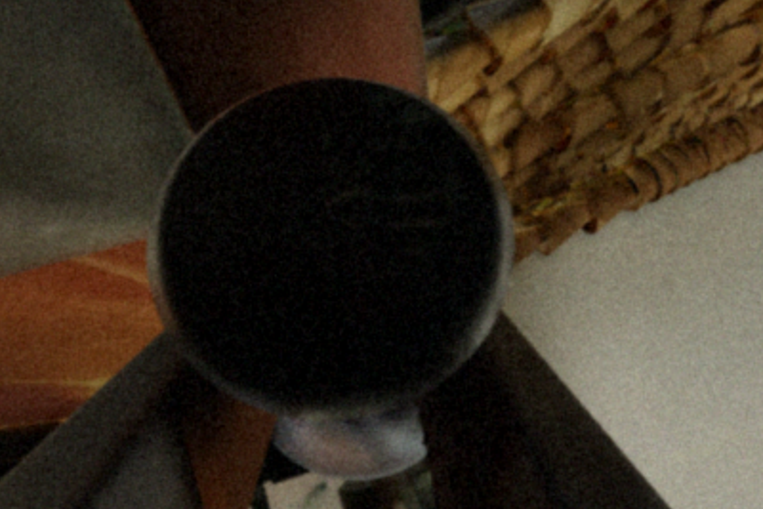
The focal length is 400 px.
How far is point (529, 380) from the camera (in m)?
0.037
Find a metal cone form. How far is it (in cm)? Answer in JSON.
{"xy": [395, 250], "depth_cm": 2.3}
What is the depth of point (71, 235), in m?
0.094
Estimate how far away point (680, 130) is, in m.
0.638
